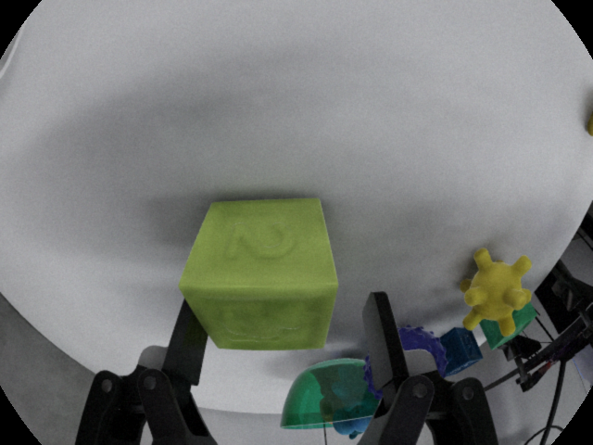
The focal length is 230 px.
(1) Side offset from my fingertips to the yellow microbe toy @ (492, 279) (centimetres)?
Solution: right: 15.0 centimetres
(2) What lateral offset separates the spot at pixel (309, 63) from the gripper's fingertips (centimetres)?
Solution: right: 1.0 centimetres
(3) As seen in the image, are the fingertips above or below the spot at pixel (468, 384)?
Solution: above
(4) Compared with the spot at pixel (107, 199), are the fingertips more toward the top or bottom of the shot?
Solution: bottom
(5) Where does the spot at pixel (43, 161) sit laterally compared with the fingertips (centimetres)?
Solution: left: 16.5 centimetres
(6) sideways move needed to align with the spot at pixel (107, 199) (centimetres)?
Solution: left: 11.0 centimetres
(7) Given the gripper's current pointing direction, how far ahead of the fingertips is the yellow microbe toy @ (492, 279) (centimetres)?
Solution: 1.3 centimetres
